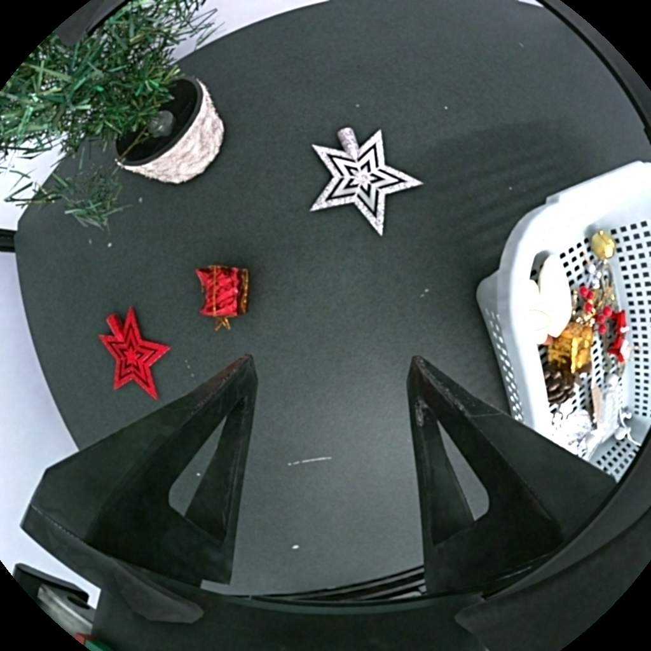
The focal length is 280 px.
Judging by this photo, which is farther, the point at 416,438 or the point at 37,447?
the point at 37,447

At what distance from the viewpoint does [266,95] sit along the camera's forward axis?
7.71 inches

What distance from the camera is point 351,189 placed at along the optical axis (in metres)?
0.198

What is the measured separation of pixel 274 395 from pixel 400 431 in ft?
0.370

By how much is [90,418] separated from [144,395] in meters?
0.121

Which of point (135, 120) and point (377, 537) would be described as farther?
point (377, 537)

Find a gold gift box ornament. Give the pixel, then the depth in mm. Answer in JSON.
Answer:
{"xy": [561, 351], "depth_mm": 178}

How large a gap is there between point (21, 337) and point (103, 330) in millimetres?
253

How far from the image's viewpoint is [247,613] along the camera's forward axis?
0.016 metres

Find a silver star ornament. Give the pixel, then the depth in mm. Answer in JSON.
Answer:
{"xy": [353, 152], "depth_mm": 190}

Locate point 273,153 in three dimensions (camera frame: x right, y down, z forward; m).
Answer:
(-0.044, -0.147, 0.203)

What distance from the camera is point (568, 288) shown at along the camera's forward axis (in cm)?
18.2

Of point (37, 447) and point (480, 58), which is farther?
point (37, 447)

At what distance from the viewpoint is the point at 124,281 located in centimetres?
22.3

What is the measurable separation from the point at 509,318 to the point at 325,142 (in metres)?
0.197

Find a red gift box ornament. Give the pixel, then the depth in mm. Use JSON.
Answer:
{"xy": [217, 287], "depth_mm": 181}

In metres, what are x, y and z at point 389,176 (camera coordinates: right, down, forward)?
(0.051, -0.119, 0.196)

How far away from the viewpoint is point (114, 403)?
9.41 inches

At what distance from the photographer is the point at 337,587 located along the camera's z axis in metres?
0.266

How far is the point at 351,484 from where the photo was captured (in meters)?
0.230

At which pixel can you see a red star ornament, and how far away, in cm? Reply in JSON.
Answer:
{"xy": [120, 334], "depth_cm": 21.8}
